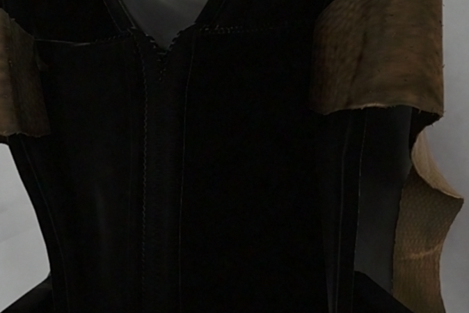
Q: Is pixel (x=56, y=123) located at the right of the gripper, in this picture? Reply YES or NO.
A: NO
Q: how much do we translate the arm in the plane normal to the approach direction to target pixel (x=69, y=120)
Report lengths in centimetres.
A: Left by 3.4 centimeters, up by 4.9 centimeters
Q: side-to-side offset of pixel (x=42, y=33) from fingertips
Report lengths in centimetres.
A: Left by 4.9 centimeters
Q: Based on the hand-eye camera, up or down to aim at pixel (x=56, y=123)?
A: Up
